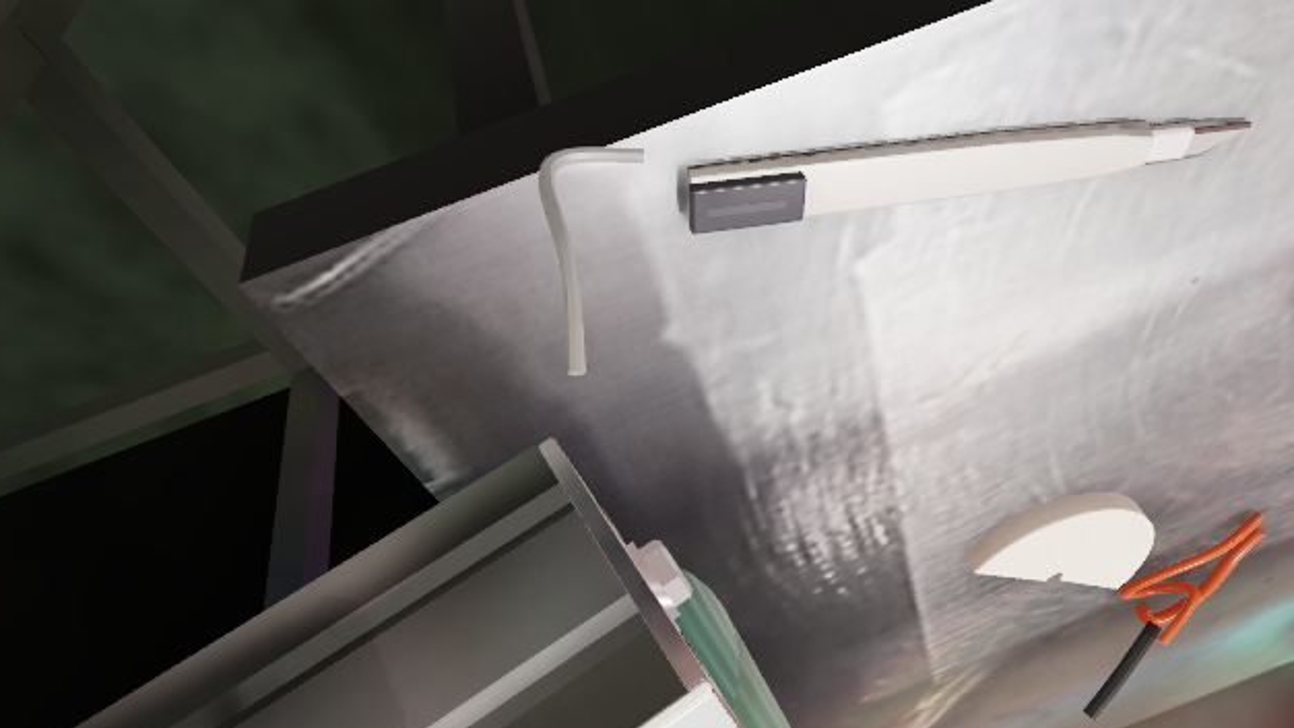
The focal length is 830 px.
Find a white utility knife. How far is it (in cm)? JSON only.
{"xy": [1008, 168], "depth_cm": 21.3}
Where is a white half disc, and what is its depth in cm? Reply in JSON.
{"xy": [1107, 541], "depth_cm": 37.1}
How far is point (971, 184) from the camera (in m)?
0.214
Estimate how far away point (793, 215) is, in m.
0.201
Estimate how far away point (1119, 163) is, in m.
0.223
